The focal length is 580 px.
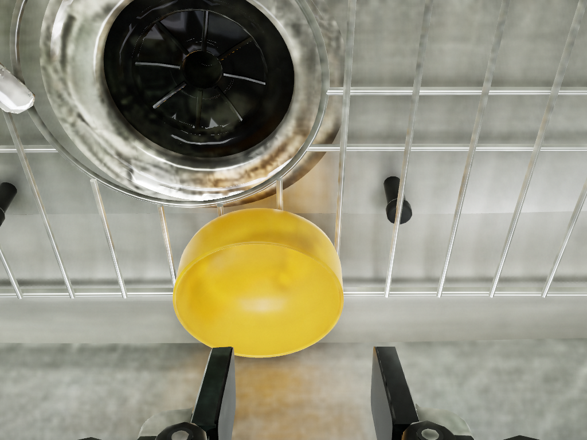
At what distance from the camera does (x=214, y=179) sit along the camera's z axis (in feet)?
0.939

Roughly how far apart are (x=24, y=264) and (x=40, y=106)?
9.8 cm

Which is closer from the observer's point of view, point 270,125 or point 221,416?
point 221,416

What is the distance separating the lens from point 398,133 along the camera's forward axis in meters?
0.267

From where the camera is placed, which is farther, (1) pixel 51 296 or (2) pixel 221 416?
(1) pixel 51 296

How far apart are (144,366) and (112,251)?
62mm

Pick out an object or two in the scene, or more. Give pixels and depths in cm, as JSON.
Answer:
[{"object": "metal sink grid", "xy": [394, 195], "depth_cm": 27.0}]

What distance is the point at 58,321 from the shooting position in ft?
1.023

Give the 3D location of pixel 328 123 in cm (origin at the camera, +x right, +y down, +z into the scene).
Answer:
(1.6, -4.4, 26.5)

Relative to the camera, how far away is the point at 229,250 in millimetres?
270

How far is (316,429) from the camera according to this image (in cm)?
26.8

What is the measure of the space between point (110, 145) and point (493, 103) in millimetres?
176

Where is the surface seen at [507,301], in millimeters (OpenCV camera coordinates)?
(117, 44, 317)

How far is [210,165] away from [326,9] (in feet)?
0.310

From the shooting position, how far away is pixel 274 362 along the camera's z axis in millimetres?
294

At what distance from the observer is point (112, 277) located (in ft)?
1.032

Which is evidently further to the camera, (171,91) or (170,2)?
(171,91)

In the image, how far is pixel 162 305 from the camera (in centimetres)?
31.5
